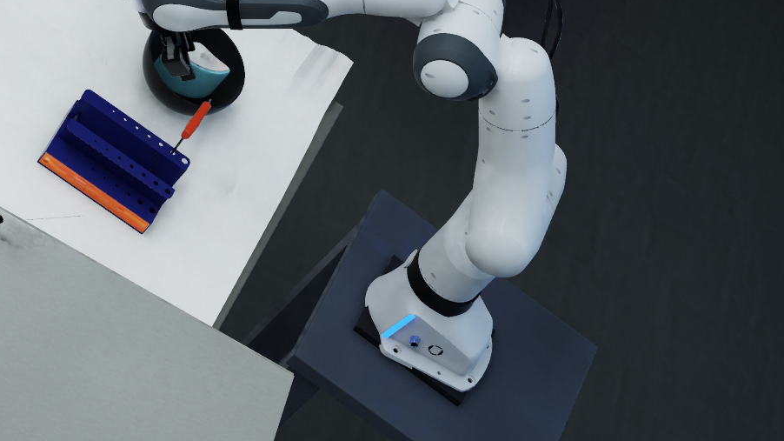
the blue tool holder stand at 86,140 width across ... 13 centimetres
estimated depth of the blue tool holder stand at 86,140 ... 429 centimetres
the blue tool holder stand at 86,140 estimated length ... 20 centimetres
